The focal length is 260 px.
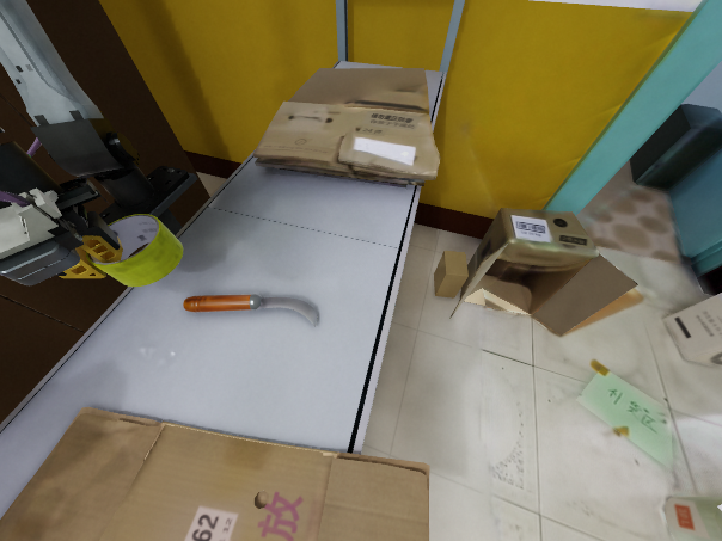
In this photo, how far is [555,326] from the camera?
118.5cm

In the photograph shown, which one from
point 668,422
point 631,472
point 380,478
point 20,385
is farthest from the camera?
point 668,422

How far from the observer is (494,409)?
1.011 m

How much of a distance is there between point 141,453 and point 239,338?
14.5cm

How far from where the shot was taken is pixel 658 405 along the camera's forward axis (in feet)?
3.389

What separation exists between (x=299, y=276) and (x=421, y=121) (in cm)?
45.2

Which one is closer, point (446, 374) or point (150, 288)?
point (150, 288)

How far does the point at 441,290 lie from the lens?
1252 mm

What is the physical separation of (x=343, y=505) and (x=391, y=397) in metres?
0.844

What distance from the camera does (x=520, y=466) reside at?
2.976 feet

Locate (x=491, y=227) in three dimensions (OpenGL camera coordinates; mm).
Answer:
(552, 181, -1102)

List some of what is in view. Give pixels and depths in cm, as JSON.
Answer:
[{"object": "small cardboard box", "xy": [448, 286], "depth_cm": 121.2}, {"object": "green paper note", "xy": [635, 423], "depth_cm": 99.4}, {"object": "yellow-green packing tape roll", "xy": [146, 263], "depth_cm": 30.1}, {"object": "brown cardboard box", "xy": [536, 268], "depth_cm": 123.9}, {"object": "curved knife", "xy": [251, 299], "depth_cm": 35.7}]

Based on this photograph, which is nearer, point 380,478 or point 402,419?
point 380,478

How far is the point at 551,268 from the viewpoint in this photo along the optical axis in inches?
44.59

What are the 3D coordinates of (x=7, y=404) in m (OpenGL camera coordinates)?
(-1.148, -0.435, -0.805)

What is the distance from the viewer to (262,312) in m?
0.370

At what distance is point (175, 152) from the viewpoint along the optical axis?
112.8 centimetres

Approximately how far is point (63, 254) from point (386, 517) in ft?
1.213
